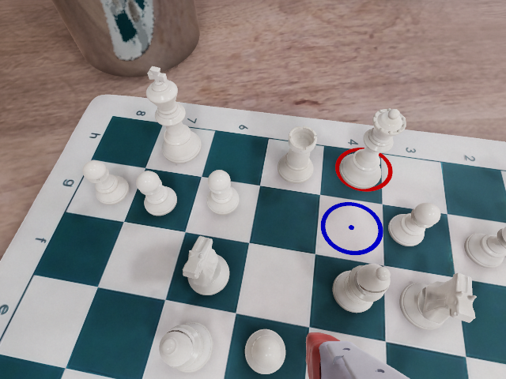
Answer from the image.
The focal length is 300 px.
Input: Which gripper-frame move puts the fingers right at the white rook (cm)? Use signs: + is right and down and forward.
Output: (+2.6, -5.7, +9.9)
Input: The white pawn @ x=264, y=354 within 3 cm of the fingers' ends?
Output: No.
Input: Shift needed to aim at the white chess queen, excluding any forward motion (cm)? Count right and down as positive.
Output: (+6.8, -5.5)
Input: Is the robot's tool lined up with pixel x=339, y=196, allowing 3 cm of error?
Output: No.
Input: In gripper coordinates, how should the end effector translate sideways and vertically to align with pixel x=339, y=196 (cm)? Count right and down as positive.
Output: (+5.3, -3.8)
